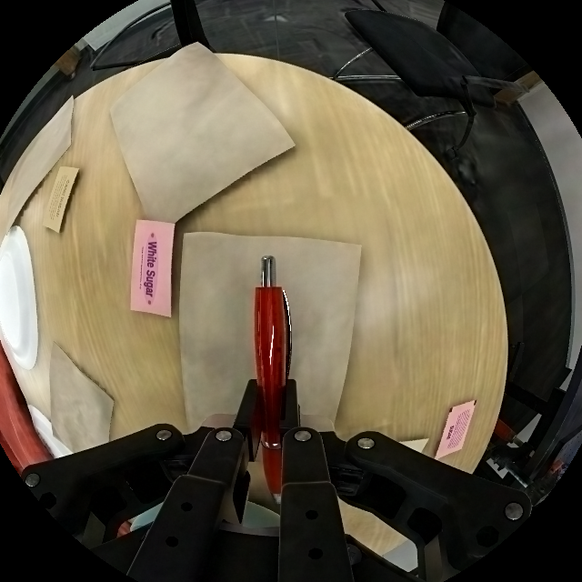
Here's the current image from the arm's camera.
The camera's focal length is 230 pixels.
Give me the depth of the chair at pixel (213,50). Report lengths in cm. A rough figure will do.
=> 34 cm or so.
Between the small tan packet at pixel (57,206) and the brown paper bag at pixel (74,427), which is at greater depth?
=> The brown paper bag, it's more distant.
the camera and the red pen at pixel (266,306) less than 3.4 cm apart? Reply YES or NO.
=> NO
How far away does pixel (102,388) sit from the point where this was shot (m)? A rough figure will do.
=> 0.14 m.
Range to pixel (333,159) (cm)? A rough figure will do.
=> It's roughly 12 cm from the lens.
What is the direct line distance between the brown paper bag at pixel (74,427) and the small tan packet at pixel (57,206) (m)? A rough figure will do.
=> Around 0.24 m.
